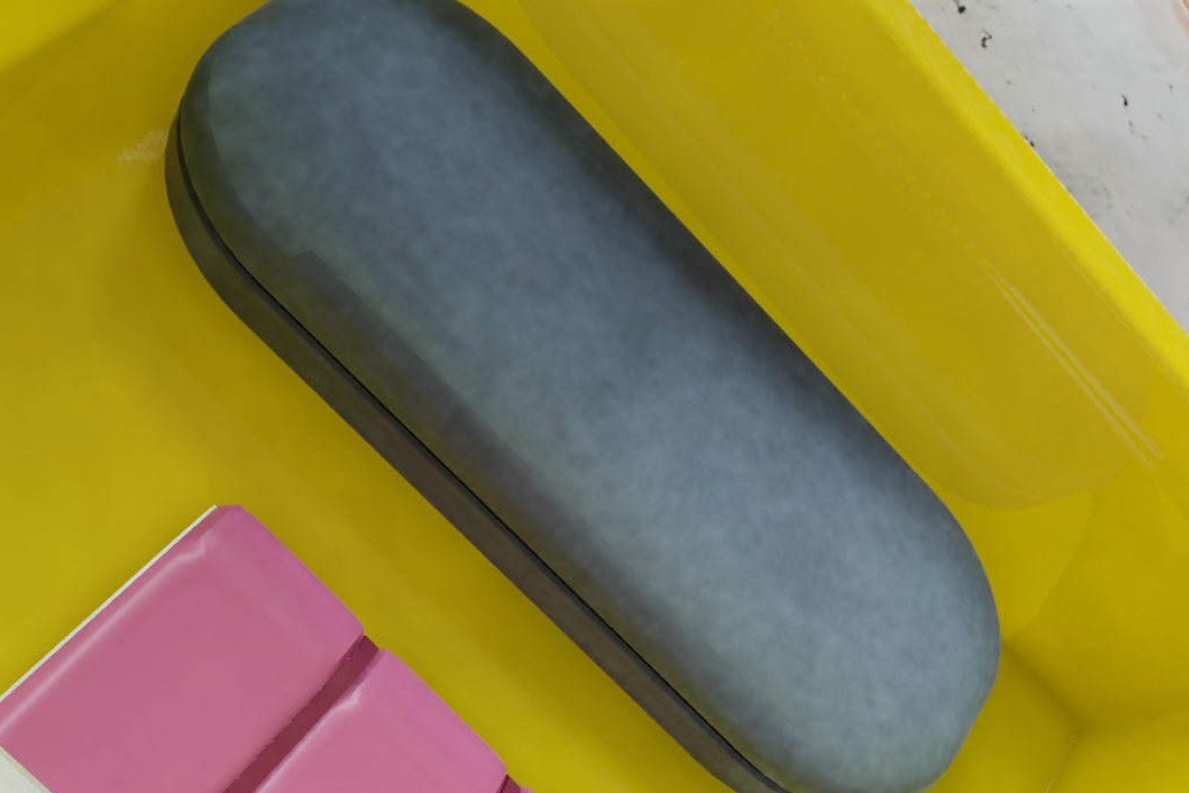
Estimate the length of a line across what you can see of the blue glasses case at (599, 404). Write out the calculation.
Physical span ≈ 15.5 cm
Edges: (225, 30), (953, 759)
Span in the image = √((953 − 225)² + (759 − 30)²) = 1030 px
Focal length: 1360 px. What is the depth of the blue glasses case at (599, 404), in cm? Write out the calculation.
Depth = focal length × physical span / span in the image = 1360 × 15.5 / 1030 = 20.5 cm
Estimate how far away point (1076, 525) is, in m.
0.237
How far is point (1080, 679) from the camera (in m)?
0.267
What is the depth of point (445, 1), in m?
0.211
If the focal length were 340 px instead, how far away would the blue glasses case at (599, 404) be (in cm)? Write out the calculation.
Depth = focal length × physical span / span in the image = 340 × 15.5 / 1030 = 5.1 cm
